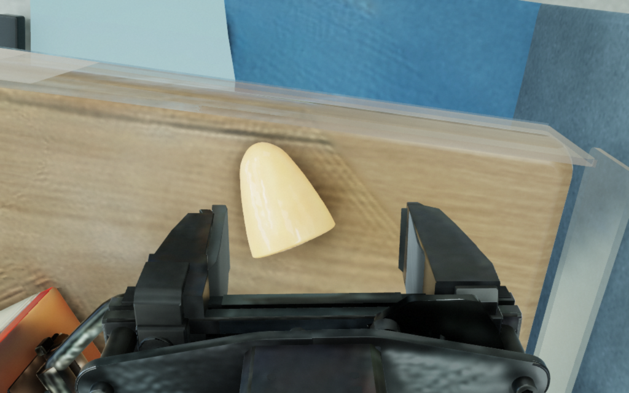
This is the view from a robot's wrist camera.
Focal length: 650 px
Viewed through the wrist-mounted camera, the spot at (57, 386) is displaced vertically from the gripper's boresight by 86 millimeters down.
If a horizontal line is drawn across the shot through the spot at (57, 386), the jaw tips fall above it.
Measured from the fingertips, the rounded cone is 56 millimeters away.
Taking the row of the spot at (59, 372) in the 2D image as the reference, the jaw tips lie above it.
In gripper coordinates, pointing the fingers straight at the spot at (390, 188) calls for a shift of 33 millimeters right and 22 millimeters down.
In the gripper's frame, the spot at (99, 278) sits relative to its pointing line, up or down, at 68 millimeters down.
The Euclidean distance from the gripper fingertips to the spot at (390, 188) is 91 millimeters.
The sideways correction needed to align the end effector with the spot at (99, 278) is 100 millimeters left.
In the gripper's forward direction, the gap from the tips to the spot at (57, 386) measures 30 millimeters.
